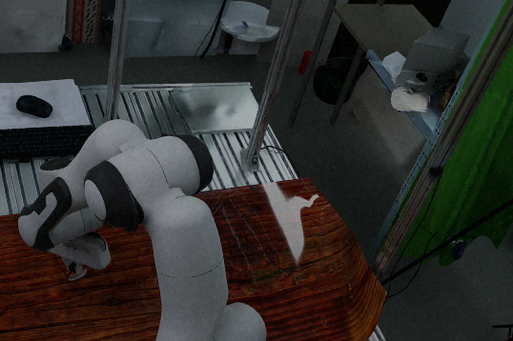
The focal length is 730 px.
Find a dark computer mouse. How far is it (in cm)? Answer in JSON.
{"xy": [40, 110], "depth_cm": 209.8}
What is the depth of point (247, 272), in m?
1.90
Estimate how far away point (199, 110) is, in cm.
230.1
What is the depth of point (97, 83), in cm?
351.2
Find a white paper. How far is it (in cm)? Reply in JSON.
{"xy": [57, 90], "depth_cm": 221.5}
